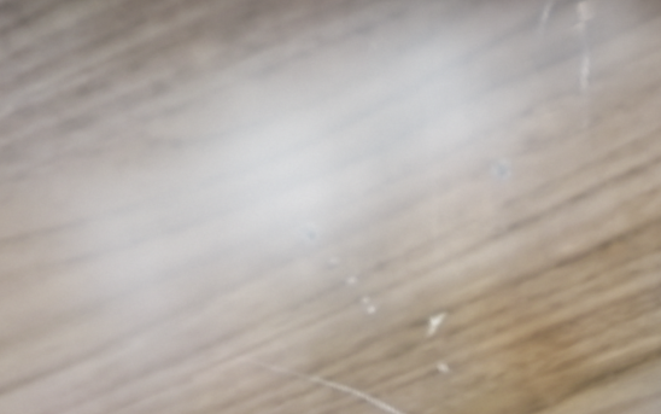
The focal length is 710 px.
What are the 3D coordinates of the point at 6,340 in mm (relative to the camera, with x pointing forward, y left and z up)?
(168, 75, -31)

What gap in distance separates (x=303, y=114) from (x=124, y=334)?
0.221 feet

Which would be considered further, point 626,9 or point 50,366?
point 50,366

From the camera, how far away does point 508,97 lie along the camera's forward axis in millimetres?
154

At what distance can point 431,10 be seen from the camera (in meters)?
0.148

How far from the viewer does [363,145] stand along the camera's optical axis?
0.156m

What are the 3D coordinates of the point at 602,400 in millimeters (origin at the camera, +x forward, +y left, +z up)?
(178, -68, -49)

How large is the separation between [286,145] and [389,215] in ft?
0.092

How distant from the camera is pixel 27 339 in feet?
0.552

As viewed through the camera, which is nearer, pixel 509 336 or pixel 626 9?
pixel 626 9

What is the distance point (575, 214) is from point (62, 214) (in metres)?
0.116

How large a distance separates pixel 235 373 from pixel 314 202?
47mm

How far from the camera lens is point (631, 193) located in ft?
0.530

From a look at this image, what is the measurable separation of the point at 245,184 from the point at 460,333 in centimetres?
6.3

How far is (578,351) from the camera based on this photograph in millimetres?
174

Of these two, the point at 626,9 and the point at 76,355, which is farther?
the point at 76,355

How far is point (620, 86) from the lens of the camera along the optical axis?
154mm

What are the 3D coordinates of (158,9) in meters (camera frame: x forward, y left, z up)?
(0.146, 0.035, 0.040)

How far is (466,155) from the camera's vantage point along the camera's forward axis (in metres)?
0.158

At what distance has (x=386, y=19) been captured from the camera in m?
0.148

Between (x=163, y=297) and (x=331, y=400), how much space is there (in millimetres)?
48
